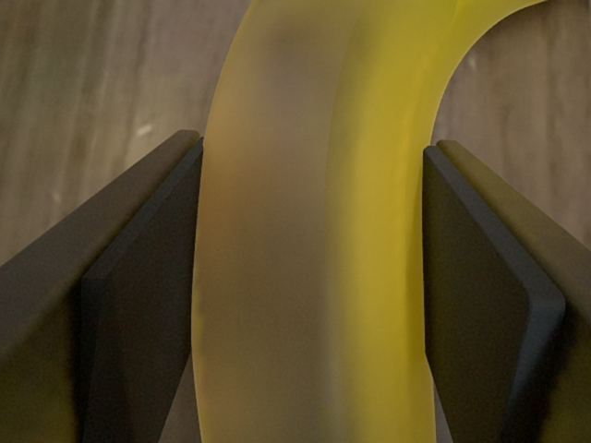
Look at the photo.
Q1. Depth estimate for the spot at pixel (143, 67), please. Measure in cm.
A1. Depth: 13.9 cm.

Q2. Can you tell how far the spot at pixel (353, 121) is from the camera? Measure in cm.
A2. Close to 7.4 cm.

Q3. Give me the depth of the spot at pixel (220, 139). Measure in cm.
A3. The spot at pixel (220, 139) sits about 8.0 cm away.

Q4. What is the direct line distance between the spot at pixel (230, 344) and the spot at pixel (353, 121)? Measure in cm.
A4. Straight line: 3.7 cm.

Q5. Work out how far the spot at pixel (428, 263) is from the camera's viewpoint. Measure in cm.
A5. 8.0 cm from the camera.

